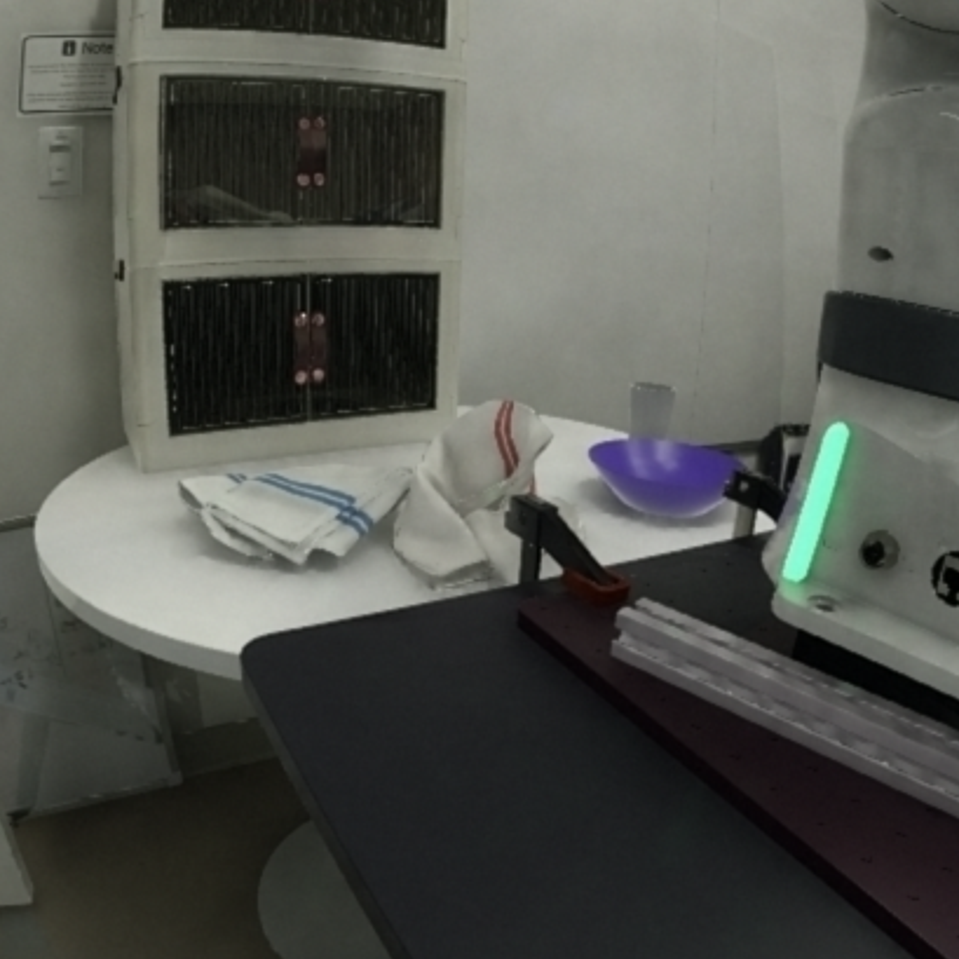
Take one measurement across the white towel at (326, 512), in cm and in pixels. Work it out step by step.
Real size ≈ 19.8 cm
Edges: (206, 523), (398, 507)
Apparent size = √((398 - 206)² + (523 - 507)²) = 193 px
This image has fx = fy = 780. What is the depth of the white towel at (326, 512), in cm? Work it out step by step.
Distance = focal length · real size / apparent size = 780 · 19.8 / 193 = 80.0 cm
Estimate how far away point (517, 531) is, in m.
0.497
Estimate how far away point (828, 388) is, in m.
0.318
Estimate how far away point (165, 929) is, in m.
1.140
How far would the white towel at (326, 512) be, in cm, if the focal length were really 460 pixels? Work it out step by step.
Distance = focal length · real size / apparent size = 460 · 19.8 / 193 = 47.2 cm
